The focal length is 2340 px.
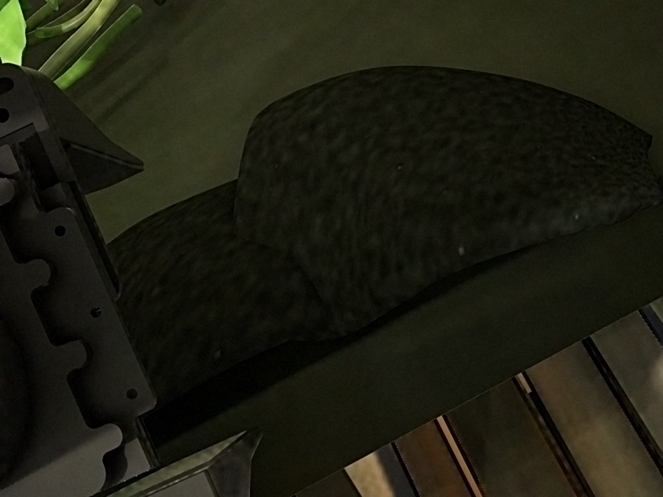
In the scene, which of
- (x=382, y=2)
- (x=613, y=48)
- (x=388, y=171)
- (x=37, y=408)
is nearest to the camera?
(x=37, y=408)

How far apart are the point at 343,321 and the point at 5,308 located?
0.397 ft

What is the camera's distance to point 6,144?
52.6 cm

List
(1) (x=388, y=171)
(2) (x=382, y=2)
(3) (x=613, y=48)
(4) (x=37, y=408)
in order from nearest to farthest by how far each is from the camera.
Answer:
(4) (x=37, y=408), (1) (x=388, y=171), (3) (x=613, y=48), (2) (x=382, y=2)

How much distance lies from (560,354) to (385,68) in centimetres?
20.2

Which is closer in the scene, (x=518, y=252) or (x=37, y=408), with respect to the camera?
(x=37, y=408)

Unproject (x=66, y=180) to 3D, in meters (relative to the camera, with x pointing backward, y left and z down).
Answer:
(-0.535, 0.061, -0.016)

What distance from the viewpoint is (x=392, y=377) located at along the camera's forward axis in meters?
0.648

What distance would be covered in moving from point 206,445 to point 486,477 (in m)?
0.158

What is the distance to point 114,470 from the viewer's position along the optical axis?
0.522m

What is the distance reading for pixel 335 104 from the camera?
0.639 metres

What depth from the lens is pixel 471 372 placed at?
654 millimetres

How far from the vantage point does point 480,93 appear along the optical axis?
25.04 inches

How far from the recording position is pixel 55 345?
20.46 inches

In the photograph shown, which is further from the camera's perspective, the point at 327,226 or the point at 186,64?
the point at 186,64

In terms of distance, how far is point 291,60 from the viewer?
76.1cm

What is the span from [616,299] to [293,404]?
9.5 cm

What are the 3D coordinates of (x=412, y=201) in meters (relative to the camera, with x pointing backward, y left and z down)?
(-0.601, -0.021, -0.012)

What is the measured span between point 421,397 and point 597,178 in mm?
87

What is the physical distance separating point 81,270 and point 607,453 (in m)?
0.302

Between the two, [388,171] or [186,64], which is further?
[186,64]

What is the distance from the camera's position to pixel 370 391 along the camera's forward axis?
25.53 inches

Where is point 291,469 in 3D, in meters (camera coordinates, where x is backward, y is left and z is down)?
(-0.656, 0.011, 0.062)
